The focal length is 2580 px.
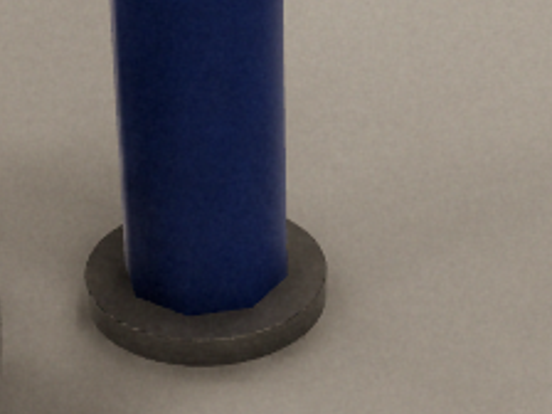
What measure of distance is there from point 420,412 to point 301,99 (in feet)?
0.59

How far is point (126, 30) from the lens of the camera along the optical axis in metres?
0.72

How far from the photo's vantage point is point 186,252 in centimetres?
75.4

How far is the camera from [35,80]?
2.968 feet

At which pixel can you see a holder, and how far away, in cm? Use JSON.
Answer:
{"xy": [218, 292], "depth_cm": 76.4}

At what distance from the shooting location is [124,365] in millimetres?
764

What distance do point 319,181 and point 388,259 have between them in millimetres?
51

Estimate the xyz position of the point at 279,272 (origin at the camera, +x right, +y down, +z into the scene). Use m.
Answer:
(0.001, 0.020, 0.778)

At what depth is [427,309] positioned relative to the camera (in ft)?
2.58

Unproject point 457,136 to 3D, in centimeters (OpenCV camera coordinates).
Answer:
(6.1, -2.4, 86.9)

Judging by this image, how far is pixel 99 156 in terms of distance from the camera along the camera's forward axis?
2.828 ft

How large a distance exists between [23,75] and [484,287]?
0.20 metres

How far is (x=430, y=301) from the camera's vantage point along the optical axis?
78.9 centimetres

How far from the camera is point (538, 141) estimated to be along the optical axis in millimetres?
865
